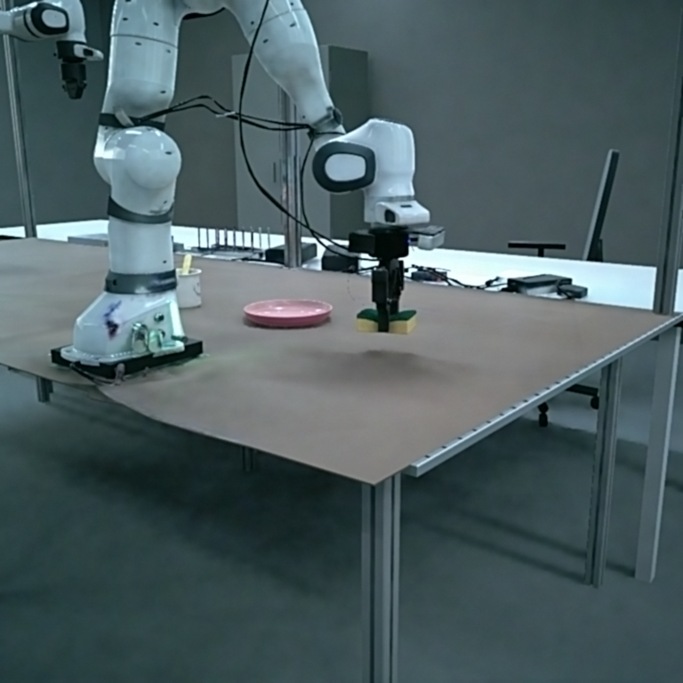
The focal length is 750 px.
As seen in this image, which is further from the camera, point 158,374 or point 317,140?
point 317,140

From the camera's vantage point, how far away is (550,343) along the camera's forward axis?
4.864 ft

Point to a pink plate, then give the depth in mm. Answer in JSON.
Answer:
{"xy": [293, 308], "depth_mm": 1793}

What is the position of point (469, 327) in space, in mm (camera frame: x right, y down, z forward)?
(274, -30, 1621)

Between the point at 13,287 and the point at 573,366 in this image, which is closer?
the point at 573,366

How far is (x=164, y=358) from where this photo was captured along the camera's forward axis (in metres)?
1.324

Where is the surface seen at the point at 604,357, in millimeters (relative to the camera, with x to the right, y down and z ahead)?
(483, 29, 1387)

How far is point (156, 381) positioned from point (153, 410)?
0.456ft

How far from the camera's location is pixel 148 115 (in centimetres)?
128.0

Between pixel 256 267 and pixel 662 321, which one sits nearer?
pixel 662 321

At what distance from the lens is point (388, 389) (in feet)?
3.938

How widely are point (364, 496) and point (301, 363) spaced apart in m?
0.367

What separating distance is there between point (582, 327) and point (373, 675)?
85.9 centimetres

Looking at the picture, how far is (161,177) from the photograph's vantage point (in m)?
1.226

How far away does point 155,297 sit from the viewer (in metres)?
1.324

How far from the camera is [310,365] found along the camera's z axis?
4.388 feet

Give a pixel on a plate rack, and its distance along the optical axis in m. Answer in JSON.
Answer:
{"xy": [241, 253], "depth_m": 2.794}

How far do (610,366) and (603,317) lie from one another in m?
0.187

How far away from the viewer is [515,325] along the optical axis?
5.364 ft
